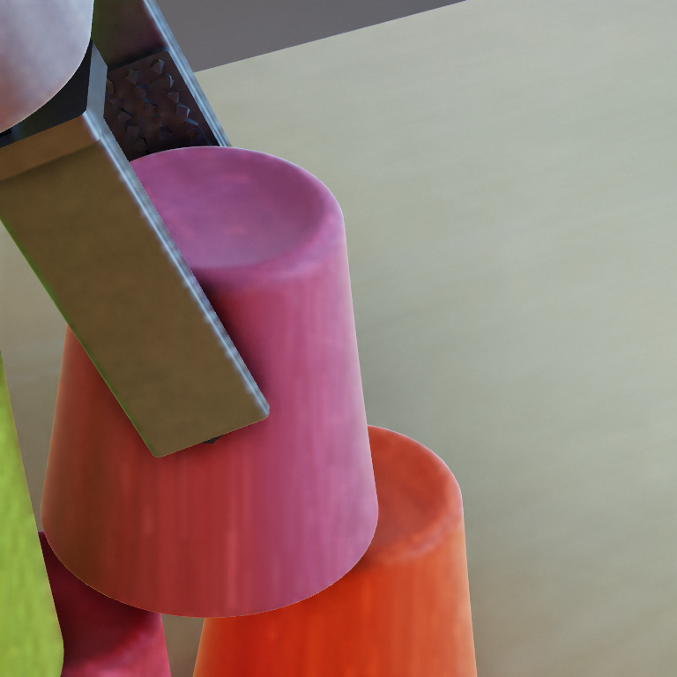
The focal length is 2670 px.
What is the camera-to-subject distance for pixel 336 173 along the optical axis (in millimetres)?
893

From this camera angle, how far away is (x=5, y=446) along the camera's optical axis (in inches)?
20.83

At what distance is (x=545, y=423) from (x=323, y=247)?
0.25 metres

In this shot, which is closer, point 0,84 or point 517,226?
point 0,84

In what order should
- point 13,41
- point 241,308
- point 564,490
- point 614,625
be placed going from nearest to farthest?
1. point 13,41
2. point 241,308
3. point 614,625
4. point 564,490

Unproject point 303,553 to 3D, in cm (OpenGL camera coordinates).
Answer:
(-0.7, -4.6, -57.2)

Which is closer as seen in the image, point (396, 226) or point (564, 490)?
point (564, 490)

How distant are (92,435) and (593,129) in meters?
0.40

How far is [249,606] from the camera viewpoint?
57.1 cm

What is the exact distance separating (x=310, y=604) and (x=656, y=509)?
0.17 meters

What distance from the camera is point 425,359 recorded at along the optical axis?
2.651 feet

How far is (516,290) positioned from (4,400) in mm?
336

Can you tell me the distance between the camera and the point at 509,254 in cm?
85.7

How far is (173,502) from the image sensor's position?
1.834 ft

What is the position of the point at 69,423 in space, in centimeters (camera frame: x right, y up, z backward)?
(-5.7, -1.8, -57.0)

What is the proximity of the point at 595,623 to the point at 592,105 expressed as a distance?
0.902ft

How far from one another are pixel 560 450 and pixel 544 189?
0.467 feet

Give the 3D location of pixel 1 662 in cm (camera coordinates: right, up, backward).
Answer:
(-6.8, -6.6, -54.2)

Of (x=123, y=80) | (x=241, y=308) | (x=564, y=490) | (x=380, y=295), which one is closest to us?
(x=241, y=308)

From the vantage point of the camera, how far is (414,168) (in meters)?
0.90

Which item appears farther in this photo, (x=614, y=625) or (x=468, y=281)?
(x=468, y=281)

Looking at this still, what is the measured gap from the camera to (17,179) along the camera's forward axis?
50.0 centimetres

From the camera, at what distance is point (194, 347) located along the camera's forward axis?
52.8 cm
